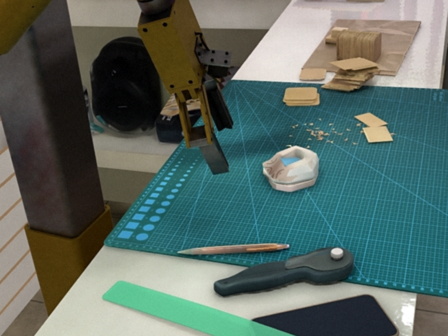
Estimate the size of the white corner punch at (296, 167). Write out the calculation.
Actual size ≈ 8.1 cm
Endpoints: (266, 178), (318, 160)
Size in pixels = √((318 - 266)² + (178 - 160)²) = 55 px
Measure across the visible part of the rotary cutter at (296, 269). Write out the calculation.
Actual size ≈ 16.9 cm
Endpoints: (213, 284), (353, 260)
Size in pixels = √((353 - 213)² + (284 - 260)²) = 142 px
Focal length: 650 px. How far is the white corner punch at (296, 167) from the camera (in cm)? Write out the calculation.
Distance = focal length · actual size / size in pixels = 650 · 8.1 / 55 = 95.7 cm
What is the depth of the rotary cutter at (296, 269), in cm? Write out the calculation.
Distance = focal length · actual size / size in pixels = 650 · 16.9 / 142 = 77.4 cm
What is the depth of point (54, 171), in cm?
140.4
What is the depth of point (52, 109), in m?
1.337
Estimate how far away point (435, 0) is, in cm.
167.7
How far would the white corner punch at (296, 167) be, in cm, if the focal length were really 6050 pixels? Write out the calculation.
Distance = focal length · actual size / size in pixels = 6050 · 8.1 / 55 = 891.0 cm
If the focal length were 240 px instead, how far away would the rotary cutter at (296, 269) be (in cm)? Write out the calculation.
Distance = focal length · actual size / size in pixels = 240 · 16.9 / 142 = 28.6 cm
